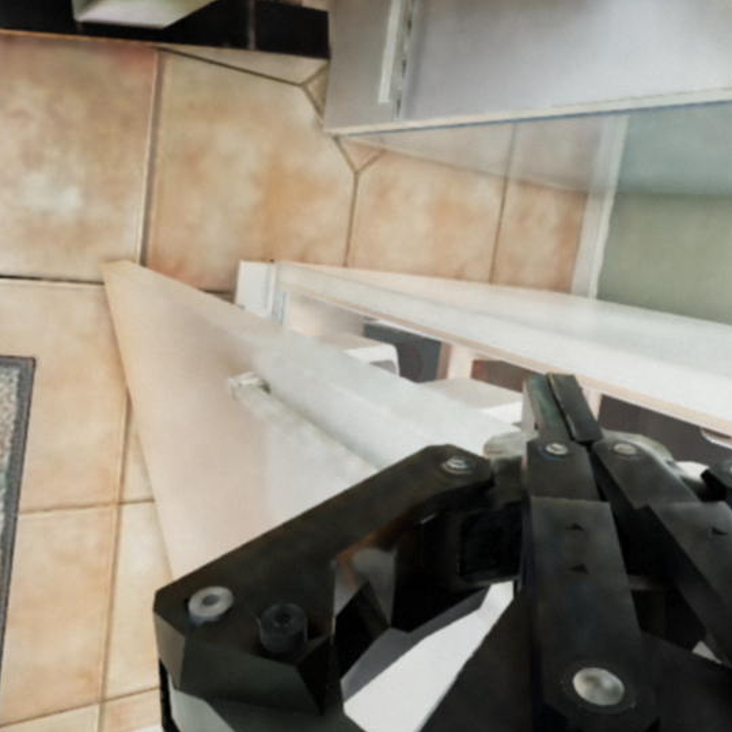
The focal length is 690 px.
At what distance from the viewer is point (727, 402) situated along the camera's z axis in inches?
18.71

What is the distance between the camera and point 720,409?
18.88 inches

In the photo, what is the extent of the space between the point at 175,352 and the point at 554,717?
0.727 metres

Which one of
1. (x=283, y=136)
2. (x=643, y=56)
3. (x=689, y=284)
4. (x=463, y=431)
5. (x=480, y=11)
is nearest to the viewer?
(x=463, y=431)

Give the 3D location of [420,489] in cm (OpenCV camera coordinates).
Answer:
(0.9, 1.9, 10.9)

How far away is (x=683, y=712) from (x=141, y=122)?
1076 millimetres

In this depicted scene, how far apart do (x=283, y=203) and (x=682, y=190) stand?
28.12 inches

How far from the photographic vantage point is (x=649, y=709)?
0.065 metres

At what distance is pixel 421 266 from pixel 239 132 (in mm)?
424

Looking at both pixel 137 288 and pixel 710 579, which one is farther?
pixel 137 288

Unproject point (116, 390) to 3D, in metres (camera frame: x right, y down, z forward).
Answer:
(-0.382, 0.036, 1.085)

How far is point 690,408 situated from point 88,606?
100.4cm

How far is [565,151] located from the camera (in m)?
0.964

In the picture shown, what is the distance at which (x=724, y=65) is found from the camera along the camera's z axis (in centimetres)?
52.8

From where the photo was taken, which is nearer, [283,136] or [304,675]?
[304,675]

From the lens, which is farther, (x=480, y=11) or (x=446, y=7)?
(x=446, y=7)

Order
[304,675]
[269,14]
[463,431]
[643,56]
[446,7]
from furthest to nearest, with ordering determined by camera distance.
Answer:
[269,14] → [446,7] → [643,56] → [463,431] → [304,675]

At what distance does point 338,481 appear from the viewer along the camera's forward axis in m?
0.460

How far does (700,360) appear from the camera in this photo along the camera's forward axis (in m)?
0.550

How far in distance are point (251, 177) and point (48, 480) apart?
557 mm

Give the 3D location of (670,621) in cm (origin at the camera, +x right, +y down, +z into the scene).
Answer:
(4.3, 3.6, 9.8)

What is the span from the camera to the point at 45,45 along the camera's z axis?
3.037ft

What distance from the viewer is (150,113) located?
1.010m
